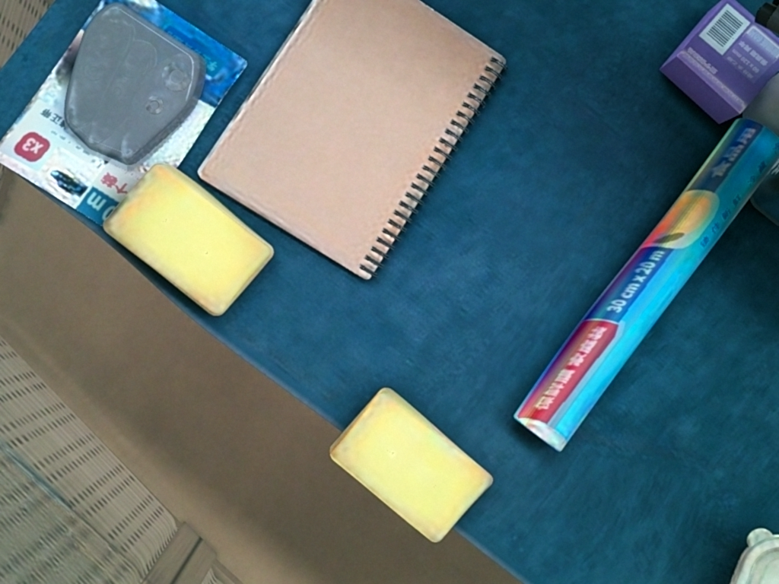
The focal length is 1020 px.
Query: Between the long blue roll near 545,405 and the purple pack near 717,68, how far is it?
Result: Roughly 290 mm in a straight line.
Query: Between the yellow sponge near 415,456 and the spiral notebook near 343,179, how far is it?
Result: Roughly 225 mm in a straight line.
Query: From where this photo was taken, how far away is the yellow sponge near 415,456?
Result: I'd say 791 mm.
Query: How broad is the yellow sponge near 415,456?
Result: Close to 71 mm.
Query: Actual length of the yellow sponge near 415,456, please.
Result: My estimate is 112 mm.
Query: Depth reading at the purple pack near 717,68?
Result: Approximately 784 mm.
